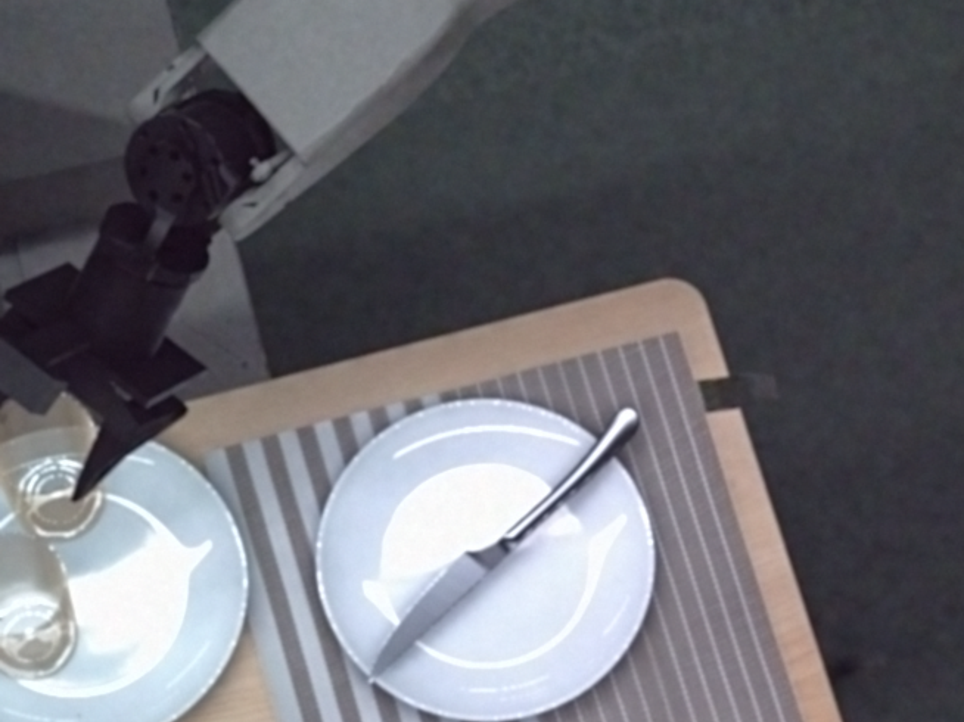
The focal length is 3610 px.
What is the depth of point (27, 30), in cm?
252.3
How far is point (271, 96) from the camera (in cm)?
190.9
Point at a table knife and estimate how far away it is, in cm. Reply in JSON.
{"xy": [434, 596], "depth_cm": 214.1}
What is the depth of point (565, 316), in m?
2.23
